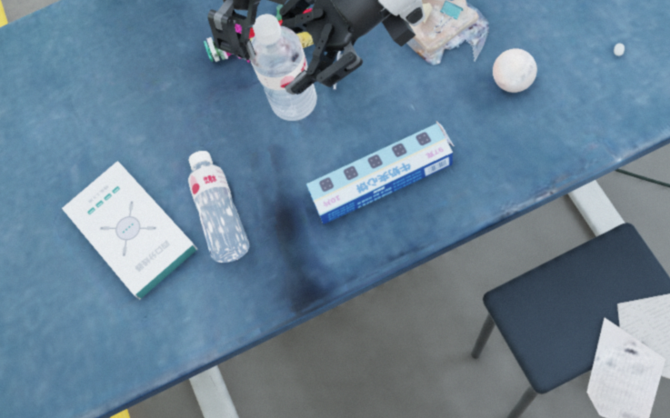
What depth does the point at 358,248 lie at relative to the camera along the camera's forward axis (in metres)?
1.135

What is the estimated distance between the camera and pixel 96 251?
118.6 cm

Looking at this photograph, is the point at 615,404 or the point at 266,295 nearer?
the point at 266,295

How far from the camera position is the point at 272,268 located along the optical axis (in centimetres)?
114.0

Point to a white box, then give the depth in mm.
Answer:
(130,214), 1174 mm

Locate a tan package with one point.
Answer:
(470, 28)

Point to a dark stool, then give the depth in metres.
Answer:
(564, 347), 1.320 metres

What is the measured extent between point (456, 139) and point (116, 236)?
52.3 cm

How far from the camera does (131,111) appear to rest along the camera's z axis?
1.271m

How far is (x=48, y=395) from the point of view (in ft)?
3.642

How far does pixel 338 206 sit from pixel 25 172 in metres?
0.516

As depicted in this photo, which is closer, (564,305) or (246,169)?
(246,169)

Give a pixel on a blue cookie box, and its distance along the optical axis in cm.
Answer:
[360, 185], 112.5 cm

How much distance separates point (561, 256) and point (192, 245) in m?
0.646

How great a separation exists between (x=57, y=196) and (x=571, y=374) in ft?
2.864

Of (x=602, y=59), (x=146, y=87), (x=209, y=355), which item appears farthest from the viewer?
(x=146, y=87)

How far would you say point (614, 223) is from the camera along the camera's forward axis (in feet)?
6.047

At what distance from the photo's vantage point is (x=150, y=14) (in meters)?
1.339

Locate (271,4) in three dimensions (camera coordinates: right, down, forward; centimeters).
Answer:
(-10.6, -34.1, 131.6)

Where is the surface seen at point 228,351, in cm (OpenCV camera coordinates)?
(-14.8, 19.8, 110.2)

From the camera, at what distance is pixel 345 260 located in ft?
3.708

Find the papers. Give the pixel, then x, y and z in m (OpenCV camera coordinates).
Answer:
(625, 389), at (0.470, 0.291, 1.280)
